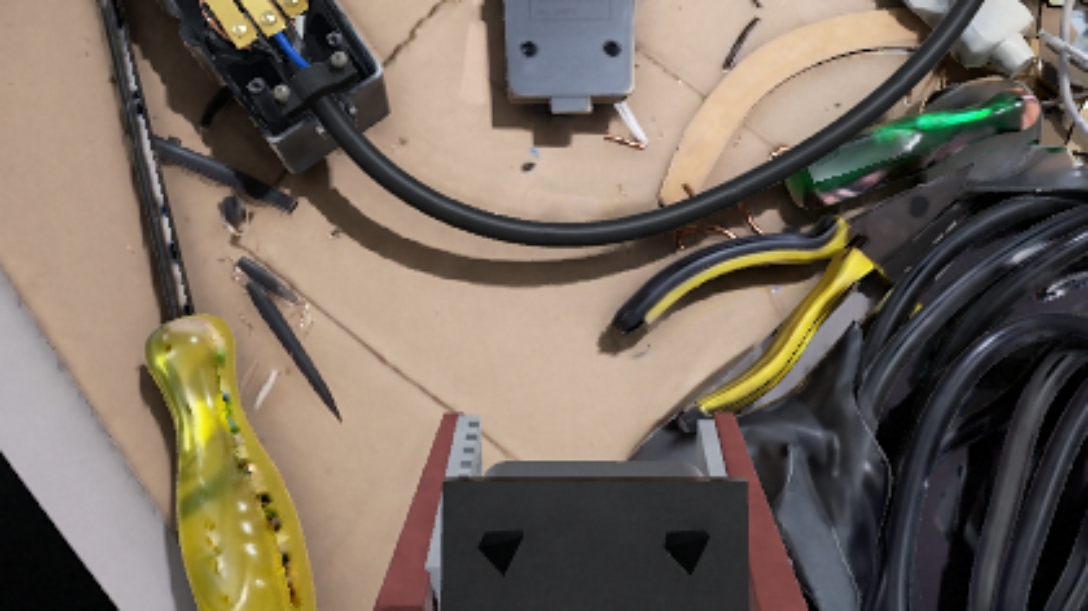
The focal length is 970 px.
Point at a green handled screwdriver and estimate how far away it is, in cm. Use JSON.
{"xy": [915, 135], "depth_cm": 34.5}
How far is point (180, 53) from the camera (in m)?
0.35
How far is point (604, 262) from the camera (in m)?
0.34
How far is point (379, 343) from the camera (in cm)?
32.7
